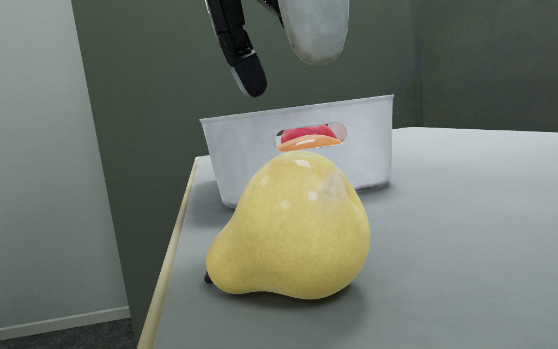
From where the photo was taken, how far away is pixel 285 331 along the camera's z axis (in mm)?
180

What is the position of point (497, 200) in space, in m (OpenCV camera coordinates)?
(0.174, 0.021, 0.338)

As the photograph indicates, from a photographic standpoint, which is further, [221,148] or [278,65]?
[278,65]

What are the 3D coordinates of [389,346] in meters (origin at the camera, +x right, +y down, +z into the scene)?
(0.042, 0.065, 0.160)

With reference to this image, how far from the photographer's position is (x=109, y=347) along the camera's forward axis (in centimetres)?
175.5

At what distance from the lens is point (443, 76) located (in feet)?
4.392

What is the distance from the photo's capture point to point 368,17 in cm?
147.6

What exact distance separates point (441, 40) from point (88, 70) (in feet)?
3.659

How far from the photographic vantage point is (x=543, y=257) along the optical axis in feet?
0.729

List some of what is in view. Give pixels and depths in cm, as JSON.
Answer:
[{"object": "yellow pear", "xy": [298, 206], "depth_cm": 17.4}]

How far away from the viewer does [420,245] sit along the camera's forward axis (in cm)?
26.1

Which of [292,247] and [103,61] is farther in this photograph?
[103,61]

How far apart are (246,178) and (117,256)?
1.773m

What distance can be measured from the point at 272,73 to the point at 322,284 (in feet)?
4.342

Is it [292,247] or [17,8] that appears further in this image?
[17,8]

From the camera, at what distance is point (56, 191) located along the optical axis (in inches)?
74.90

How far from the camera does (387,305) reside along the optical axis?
0.192 metres

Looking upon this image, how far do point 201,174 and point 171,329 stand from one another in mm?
545
